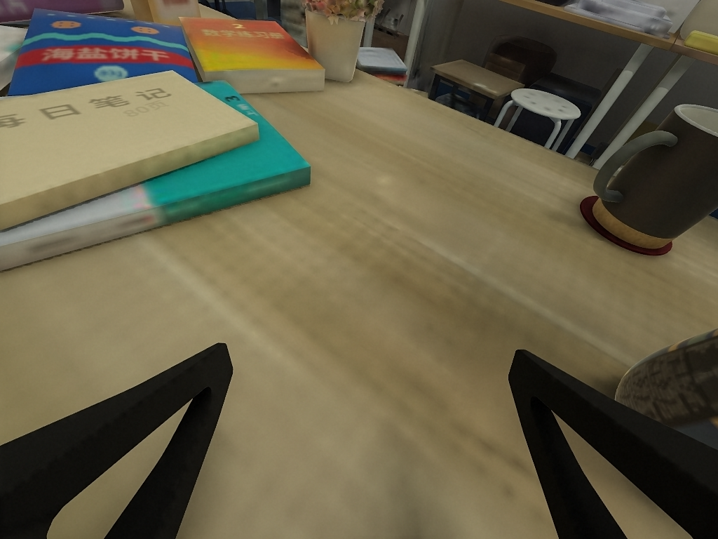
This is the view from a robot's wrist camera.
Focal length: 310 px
Input: The beige notebook at <43, 175> — depth in cm? Reply in plain English.
Output: Approximately 19.7 centimeters.
Input: Does the orange book at <285, 68> appear deeper in the image than the dark grey mug at <641, 206>? True or false?
Output: true
Input: depth from camera for the teal book at <29, 244>
(in cm) Reply in plain English.
Output: That's 18.7 centimeters.
Input: the depth at the dark red round coaster at <587, 210> in cm? Reply in plain English.
Output: The depth is 32.8 centimeters.
Input: the spot at pixel <79, 153> or the spot at pixel <711, 384> nearer to camera
Reply in plain English.
Output: Going with the spot at pixel <711, 384>.
